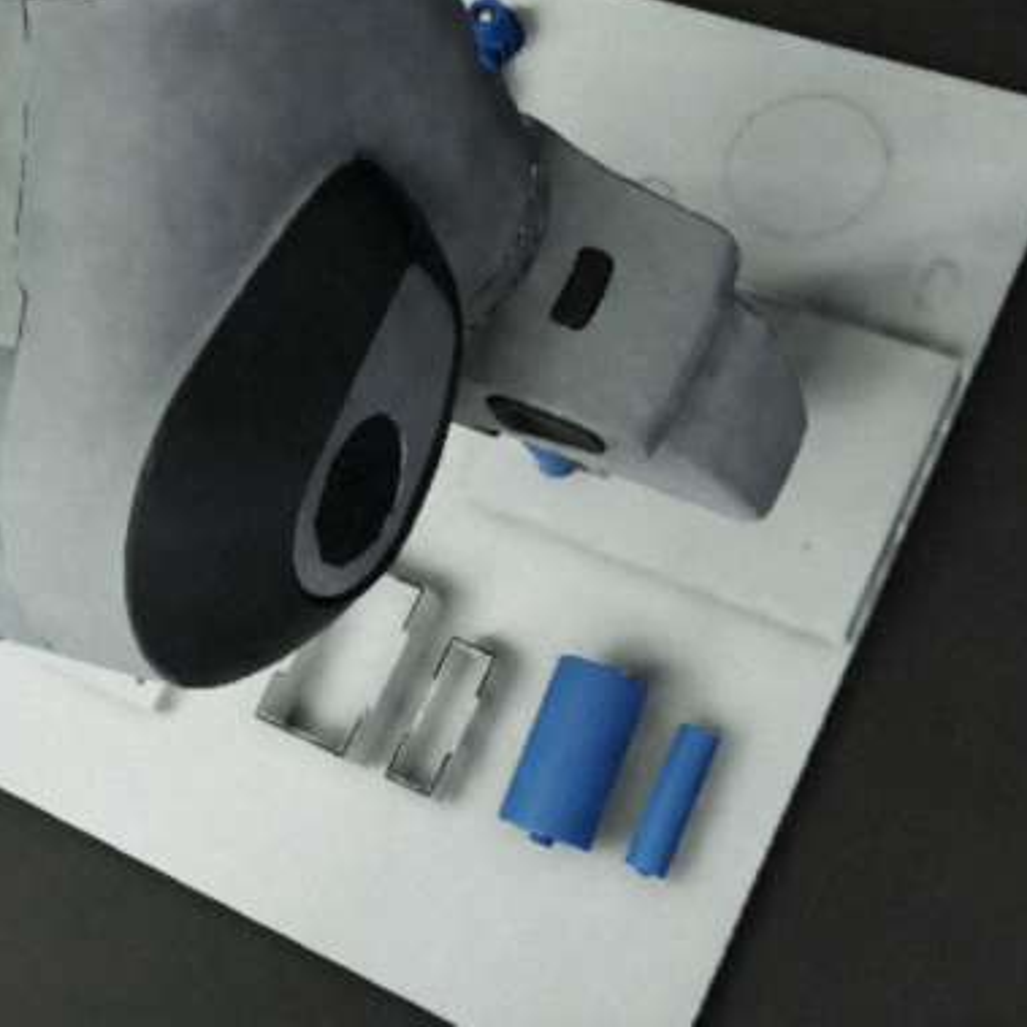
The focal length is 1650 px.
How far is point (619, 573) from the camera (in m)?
0.585
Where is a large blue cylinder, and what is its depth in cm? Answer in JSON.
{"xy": [592, 703], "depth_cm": 53.8}
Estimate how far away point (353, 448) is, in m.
0.324
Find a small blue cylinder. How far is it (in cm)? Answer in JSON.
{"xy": [678, 770], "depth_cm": 54.2}
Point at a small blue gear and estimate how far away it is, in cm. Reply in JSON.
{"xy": [499, 42], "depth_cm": 66.0}
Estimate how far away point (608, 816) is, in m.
0.558
